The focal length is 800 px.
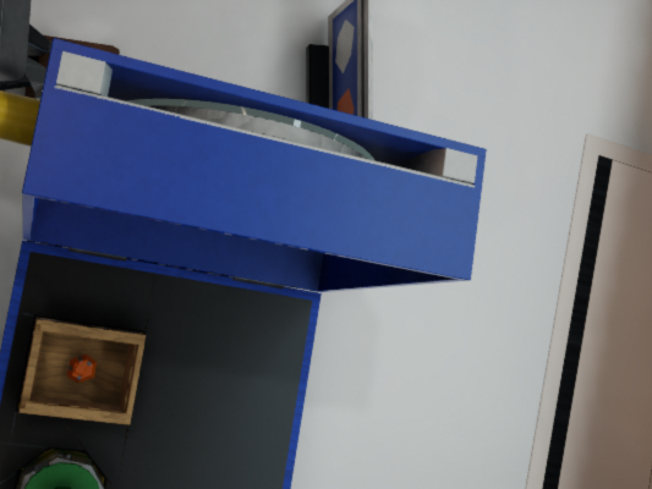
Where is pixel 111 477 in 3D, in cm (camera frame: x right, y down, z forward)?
(-11.4, 12.4, 42.6)

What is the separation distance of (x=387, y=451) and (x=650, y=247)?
25.8 centimetres

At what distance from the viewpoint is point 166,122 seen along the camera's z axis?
0.913ft

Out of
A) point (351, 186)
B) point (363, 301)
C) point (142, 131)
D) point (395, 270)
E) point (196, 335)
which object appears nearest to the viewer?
point (142, 131)

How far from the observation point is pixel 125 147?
272 mm

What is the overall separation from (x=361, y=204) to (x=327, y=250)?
2.2cm

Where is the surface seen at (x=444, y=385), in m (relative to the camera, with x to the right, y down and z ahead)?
(0.081, 0.096, 0.549)

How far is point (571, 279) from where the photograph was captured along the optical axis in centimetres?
58.7

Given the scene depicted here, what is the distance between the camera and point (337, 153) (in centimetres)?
30.0

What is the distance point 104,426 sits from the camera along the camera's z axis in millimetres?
426

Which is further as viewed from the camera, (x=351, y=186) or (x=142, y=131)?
(x=351, y=186)

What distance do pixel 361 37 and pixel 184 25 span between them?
113 millimetres

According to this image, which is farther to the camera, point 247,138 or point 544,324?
point 544,324

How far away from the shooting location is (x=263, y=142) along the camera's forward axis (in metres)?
0.290

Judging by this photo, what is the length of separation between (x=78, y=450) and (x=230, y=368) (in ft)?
0.297

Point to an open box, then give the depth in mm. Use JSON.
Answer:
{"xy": [43, 358], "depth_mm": 422}

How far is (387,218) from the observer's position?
305mm

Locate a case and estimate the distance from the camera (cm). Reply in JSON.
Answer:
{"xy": [241, 429], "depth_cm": 45.1}

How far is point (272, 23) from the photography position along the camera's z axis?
1.702 ft
